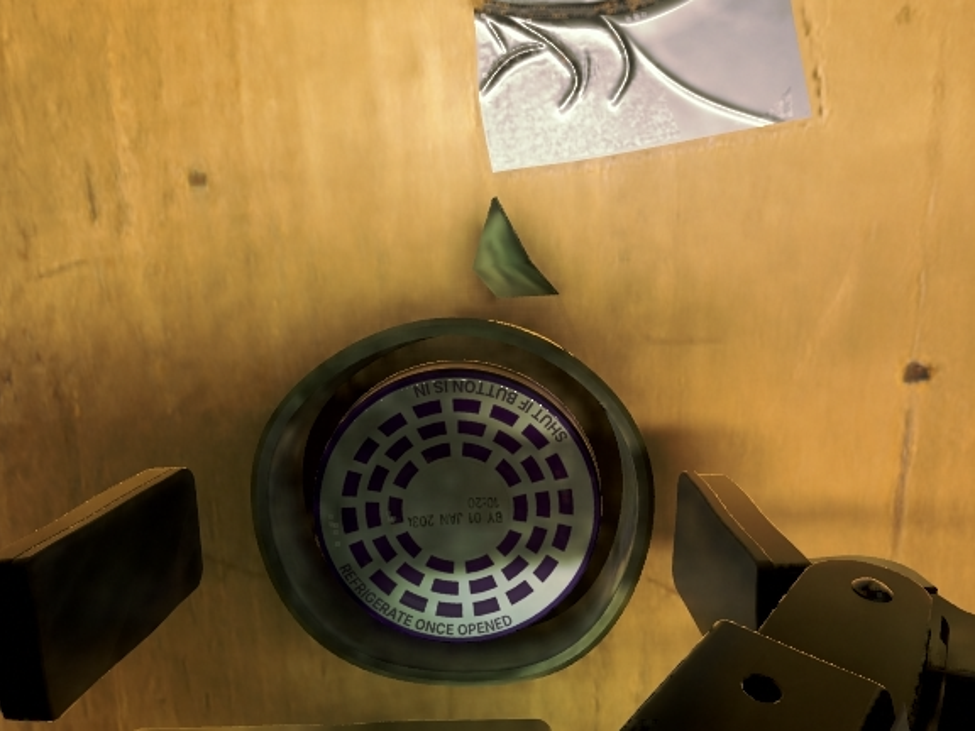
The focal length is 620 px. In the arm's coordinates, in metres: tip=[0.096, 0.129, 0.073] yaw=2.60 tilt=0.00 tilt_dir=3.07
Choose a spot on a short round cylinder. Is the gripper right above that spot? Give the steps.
Short round cylinder: at (400, 650)
Spot straight below the gripper: (456, 467)
Error right in the image ≈ -0.012 m
Error up in the image ≈ -0.040 m
Image right, in the arm's axes = (cos(yaw), sin(yaw)) = (cos(2.60), sin(2.60)) = (-0.857, 0.516)
Image up, in the arm's axes = (-sin(yaw), cos(yaw)) = (-0.516, -0.857)
Move = error right × image right + error up × image up = -0.012 × (-0.857, 0.516) + (-0.040) × (-0.516, -0.857) = (0.031, 0.028) m
Goal = tip + move = (0.096, 0.129) + (0.031, 0.028) = (0.127, 0.157) m
Distance to move = √(0.031² + 0.028²) = 0.042 m
Lined up (within 0.02 m)? 0.042 ≥ 0.02, so no
